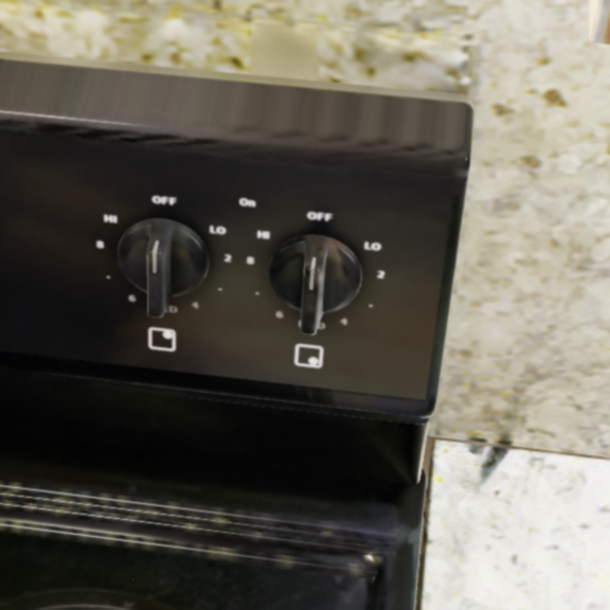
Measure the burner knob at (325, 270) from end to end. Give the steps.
Physical size ≈ 4.2 cm
Edge pixels: (281, 299), (353, 253)
Apparent size = √((353 − 281)² + (299 − 253)²) = 85 px
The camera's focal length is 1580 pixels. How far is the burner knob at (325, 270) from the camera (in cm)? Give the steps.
Depth = focal length × physical size / apparent size = 1580 × 4.2 / 85 = 78.1 cm
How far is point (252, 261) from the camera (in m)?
0.744
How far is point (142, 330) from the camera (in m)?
0.781
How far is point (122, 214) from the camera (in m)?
0.740
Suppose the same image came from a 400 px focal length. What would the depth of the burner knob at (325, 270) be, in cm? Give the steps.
Depth = focal length × physical size / apparent size = 400 × 4.2 / 85 = 19.8 cm
